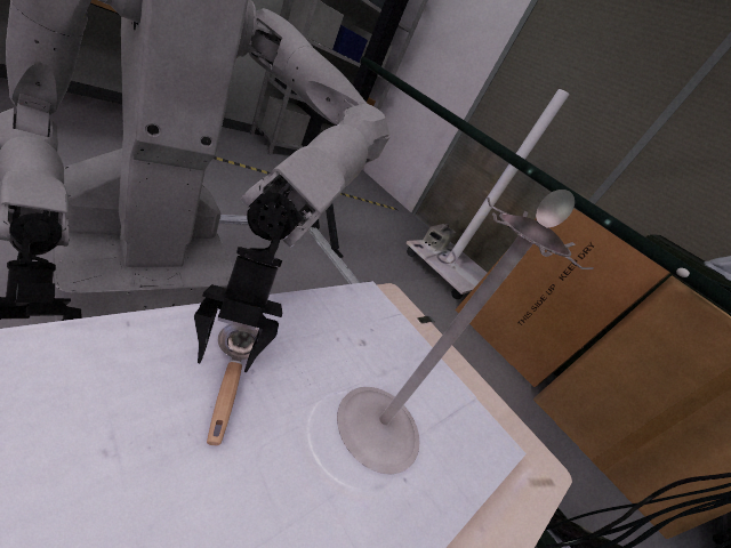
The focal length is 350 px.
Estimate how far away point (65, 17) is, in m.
0.70
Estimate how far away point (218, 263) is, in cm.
127.1
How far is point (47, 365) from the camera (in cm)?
42.3
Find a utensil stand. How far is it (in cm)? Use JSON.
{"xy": [394, 446], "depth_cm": 52.5}
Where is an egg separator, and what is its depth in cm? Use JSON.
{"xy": [239, 343], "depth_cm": 56.9}
